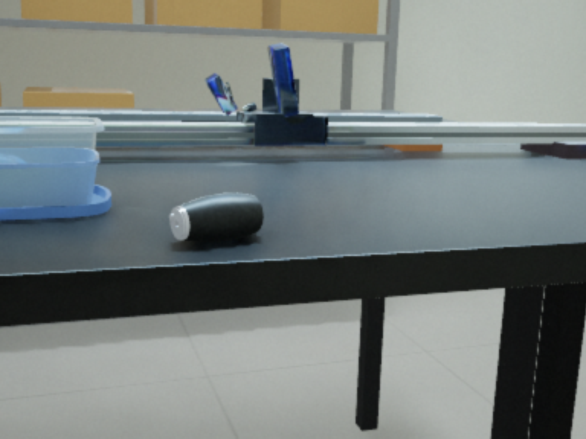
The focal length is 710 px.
Q: Which of the black barrel-shaped cylinder at pixel <237, 215> or point <77, 203> is the shorter distance from the camera?
A: The black barrel-shaped cylinder at pixel <237, 215>
Q: Looking at this photo, what's the depth of point <3, 218> (meters)?
A: 0.427 m
Q: Distance of point <40, 186> from camera < 0.19 m? (Y/N)
A: N
Q: i need the depth for point <8, 182>
(Unit: meters)
A: 0.430 m
